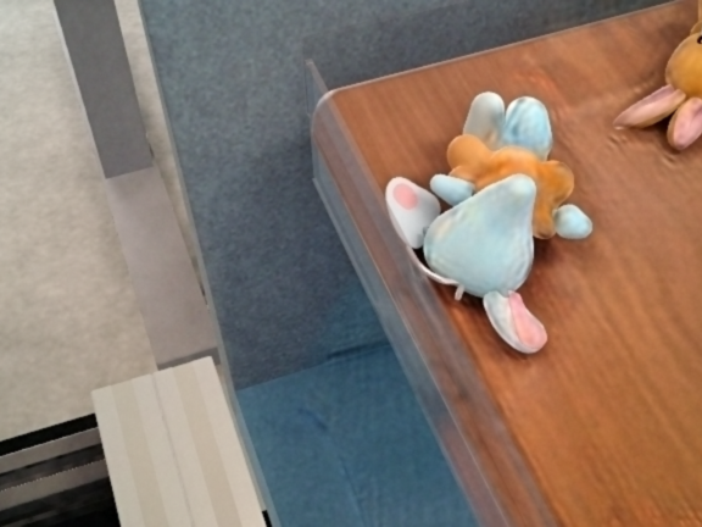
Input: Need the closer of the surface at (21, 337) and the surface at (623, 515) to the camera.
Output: the surface at (623, 515)
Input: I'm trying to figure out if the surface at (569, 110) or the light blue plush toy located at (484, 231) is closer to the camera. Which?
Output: the light blue plush toy located at (484, 231)
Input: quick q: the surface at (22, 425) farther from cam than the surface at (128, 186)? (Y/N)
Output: N
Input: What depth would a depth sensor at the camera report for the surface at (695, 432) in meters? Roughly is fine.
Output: 0.35 meters
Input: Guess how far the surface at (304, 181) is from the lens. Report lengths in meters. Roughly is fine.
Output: 0.51 meters
